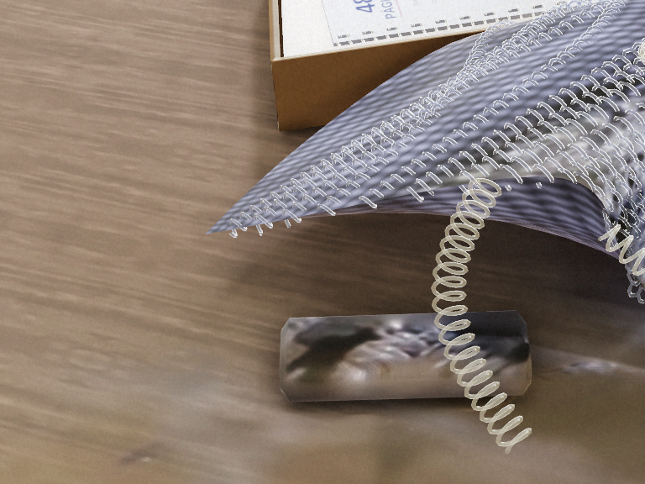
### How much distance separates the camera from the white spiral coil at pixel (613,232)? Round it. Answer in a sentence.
In this image, the depth of the white spiral coil at pixel (613,232) is roughly 52 cm.

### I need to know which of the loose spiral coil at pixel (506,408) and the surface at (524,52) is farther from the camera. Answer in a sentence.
In this photo, of the loose spiral coil at pixel (506,408) and the surface at (524,52), the more distant one is the surface at (524,52).

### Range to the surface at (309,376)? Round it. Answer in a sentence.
In camera coordinates, the surface at (309,376) has a depth of 55 cm.

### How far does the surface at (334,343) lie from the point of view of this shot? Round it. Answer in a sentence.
By my estimate, the surface at (334,343) is 56 cm from the camera.

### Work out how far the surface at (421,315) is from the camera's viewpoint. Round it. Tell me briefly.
The surface at (421,315) is at a depth of 57 cm.

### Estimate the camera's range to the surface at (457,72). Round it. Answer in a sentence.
The estimated depth of the surface at (457,72) from the camera is 62 cm.

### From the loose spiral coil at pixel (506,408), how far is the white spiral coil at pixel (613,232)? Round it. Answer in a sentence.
Taking depth into account, the loose spiral coil at pixel (506,408) and the white spiral coil at pixel (613,232) are 10 cm apart.

